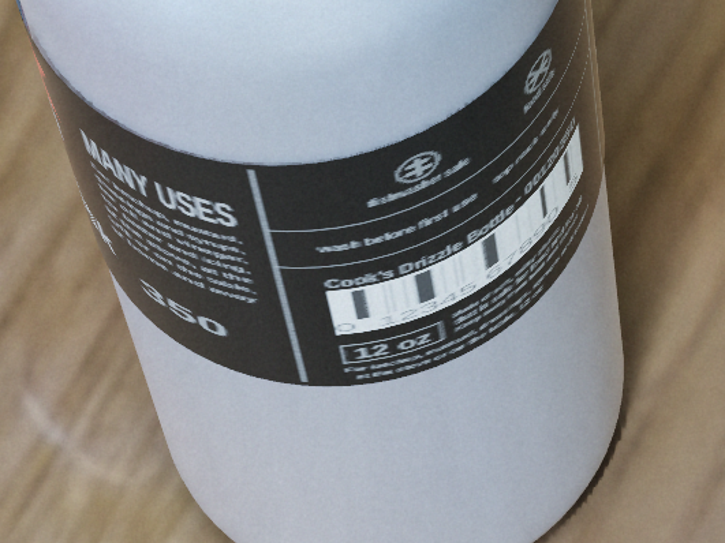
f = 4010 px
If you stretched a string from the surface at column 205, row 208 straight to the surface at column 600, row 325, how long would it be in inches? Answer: The Euclidean distance from the surface at column 205, row 208 to the surface at column 600, row 325 measures 3 in.
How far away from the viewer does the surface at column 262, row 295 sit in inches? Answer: From where the picture was taken, the surface at column 262, row 295 is about 17 in away.
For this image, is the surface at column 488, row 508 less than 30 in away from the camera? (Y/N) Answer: Y.
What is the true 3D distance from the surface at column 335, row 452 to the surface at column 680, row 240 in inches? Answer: The distance separating the surface at column 335, row 452 and the surface at column 680, row 240 is roughly 3 in.
